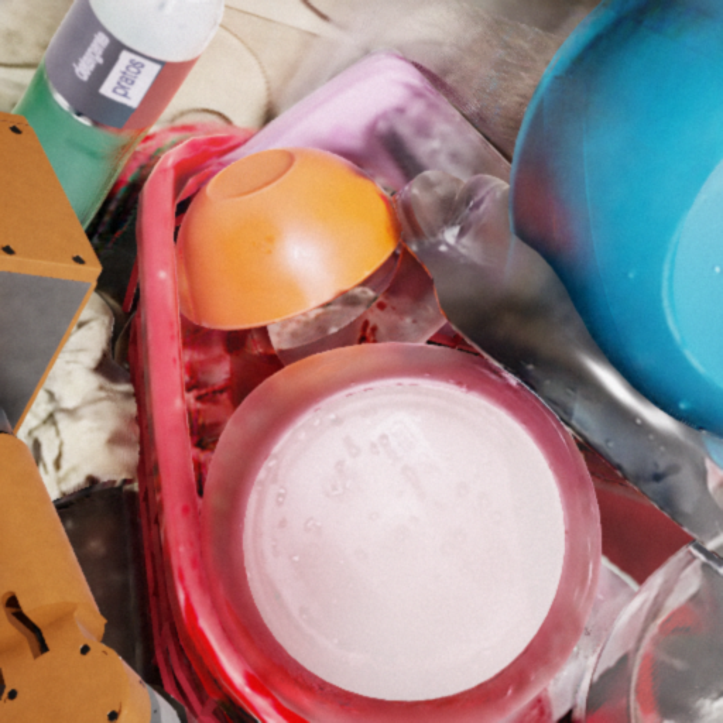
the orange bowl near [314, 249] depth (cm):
103.8
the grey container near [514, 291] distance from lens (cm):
98.8
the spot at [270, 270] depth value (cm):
103.7
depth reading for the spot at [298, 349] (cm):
112.3
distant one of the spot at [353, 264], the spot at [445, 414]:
spot at [353, 264]
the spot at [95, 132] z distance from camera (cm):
101.0
